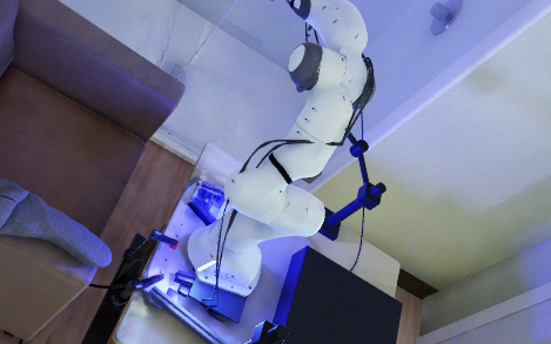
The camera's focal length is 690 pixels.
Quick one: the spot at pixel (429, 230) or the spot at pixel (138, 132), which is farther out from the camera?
spot at pixel (429, 230)
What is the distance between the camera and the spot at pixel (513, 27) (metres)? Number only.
2.15
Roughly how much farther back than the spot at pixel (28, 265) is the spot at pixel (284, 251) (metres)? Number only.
0.31
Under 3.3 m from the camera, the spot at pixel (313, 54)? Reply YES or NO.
YES.
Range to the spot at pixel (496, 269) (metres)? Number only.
3.01
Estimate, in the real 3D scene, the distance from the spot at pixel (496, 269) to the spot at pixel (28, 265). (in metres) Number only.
2.02
